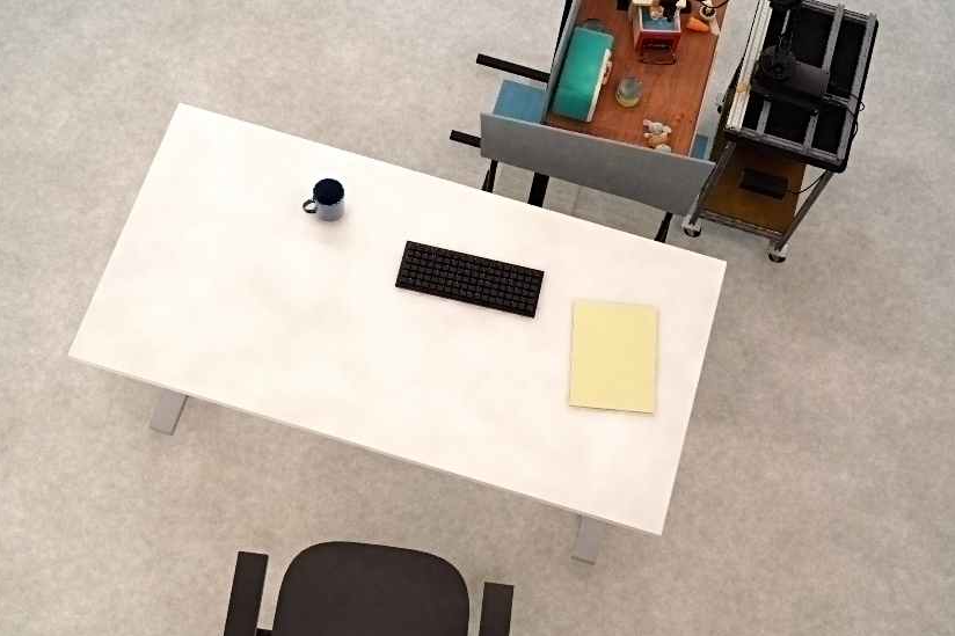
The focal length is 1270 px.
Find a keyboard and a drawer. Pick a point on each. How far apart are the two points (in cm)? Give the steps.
Keyboard: pixel (502, 278), depth ≈ 320.7 cm
Drawer: pixel (660, 38), depth ≈ 351.7 cm
Difference across the image ≈ 81.2 cm
Depth difference = 351.7 - 320.7 = 31.0 cm
Distance = sqrt(difference across the image^2 + depth difference^2) = sqrt(81.2^2 + 31.0^2) = 86.9 cm
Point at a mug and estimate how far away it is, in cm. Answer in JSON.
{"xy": [326, 206], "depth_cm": 317.4}
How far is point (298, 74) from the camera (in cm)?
424.6
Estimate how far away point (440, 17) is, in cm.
435.7
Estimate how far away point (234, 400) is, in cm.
307.5
